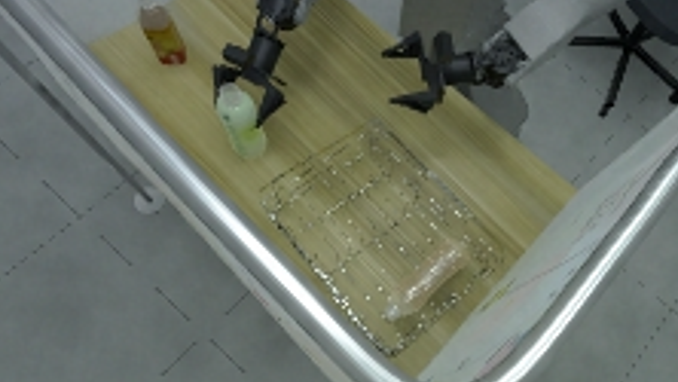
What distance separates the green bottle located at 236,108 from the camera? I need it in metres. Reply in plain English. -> Somewhere near 1.00 m.
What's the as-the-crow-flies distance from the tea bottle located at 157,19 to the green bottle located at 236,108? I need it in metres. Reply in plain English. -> About 0.28 m.
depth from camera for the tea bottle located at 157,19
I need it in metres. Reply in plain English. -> Roughly 1.12 m from the viewpoint.
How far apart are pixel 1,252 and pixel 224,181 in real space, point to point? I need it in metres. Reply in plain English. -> Close to 1.14 m.
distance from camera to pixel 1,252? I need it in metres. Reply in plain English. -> It's about 1.87 m away.
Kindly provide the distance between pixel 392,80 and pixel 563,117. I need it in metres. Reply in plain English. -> About 1.15 m, straight-line.
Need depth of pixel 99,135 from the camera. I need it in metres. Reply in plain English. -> Close to 2.04 m.
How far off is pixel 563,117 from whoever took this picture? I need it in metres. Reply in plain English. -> That's 2.03 m.
